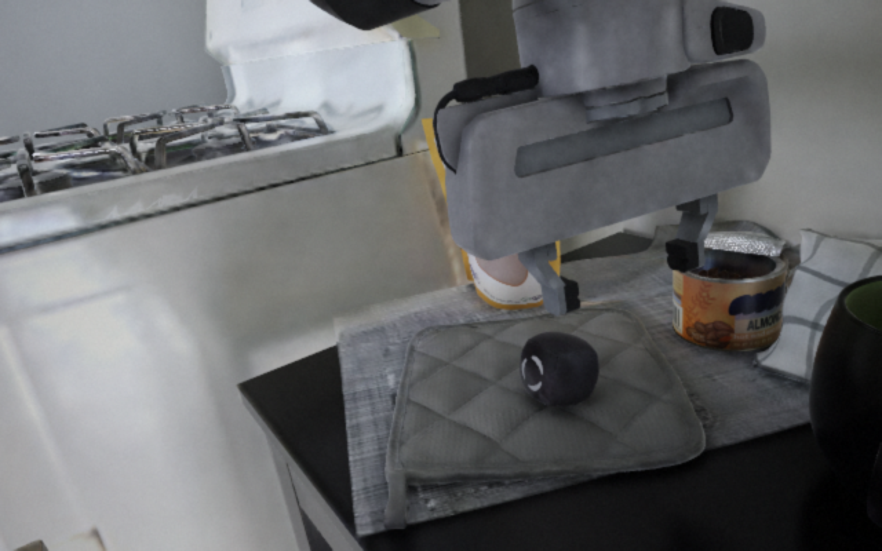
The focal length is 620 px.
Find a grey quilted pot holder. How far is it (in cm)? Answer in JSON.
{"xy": [434, 430], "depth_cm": 42.4}
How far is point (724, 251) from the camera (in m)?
0.537
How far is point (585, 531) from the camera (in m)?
0.340
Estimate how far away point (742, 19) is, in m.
0.326
